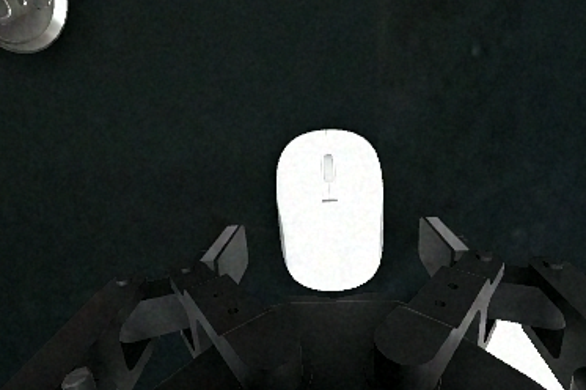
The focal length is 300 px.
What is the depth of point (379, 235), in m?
0.165
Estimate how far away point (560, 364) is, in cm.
8.2
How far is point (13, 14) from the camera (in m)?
0.138
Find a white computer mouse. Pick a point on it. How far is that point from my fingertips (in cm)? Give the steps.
Where the fingertips would meet: pixel (332, 235), depth ≈ 15.5 cm
White computer mouse: pixel (349, 175), depth ≈ 15.8 cm
Forward = object depth − fingertip depth = 15.8 − 15.5 = 0.3 cm
Right of the fingertips ≈ 0.9 cm
Down from the fingertips ≈ -3.0 cm
Total distance = √(forward² + right² + down²) = √(0.3² + 0.9² + (-3.0)²) = 3.1 cm
